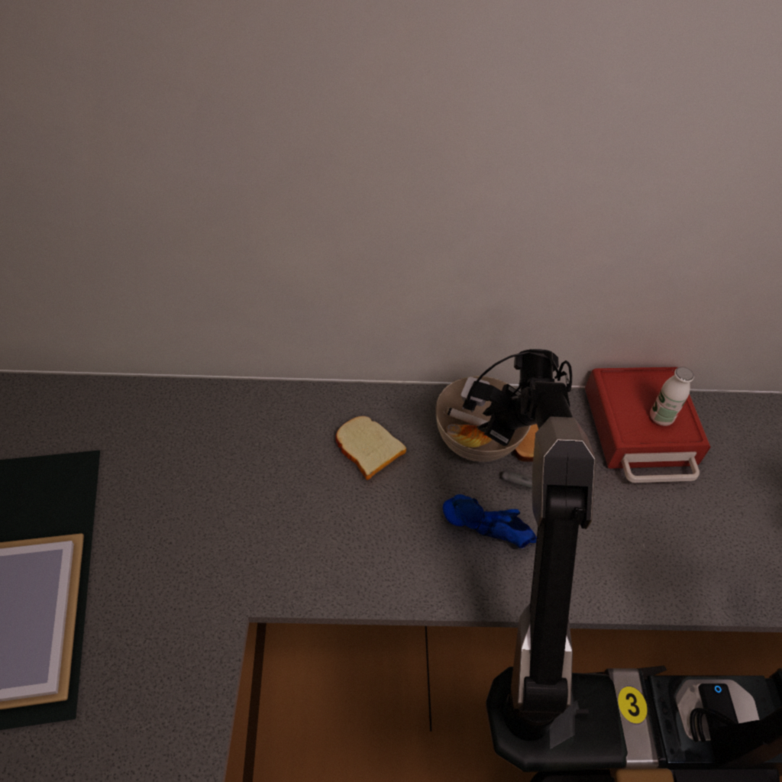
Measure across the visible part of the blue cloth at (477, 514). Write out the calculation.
True span ≈ 17.9 cm
Endpoints: (443, 502), (535, 534)
Span in pixels = √((535 - 443)² + (534 - 502)²) = 97 px
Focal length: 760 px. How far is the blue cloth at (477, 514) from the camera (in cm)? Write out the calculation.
Depth = focal length × true span / span in pixels = 760 × 17.9 / 97 = 140.2 cm
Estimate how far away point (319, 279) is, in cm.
144.3
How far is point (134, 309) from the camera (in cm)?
150.1
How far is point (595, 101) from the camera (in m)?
1.165
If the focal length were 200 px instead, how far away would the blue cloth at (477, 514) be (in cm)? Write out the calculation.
Depth = focal length × true span / span in pixels = 200 × 17.9 / 97 = 36.9 cm
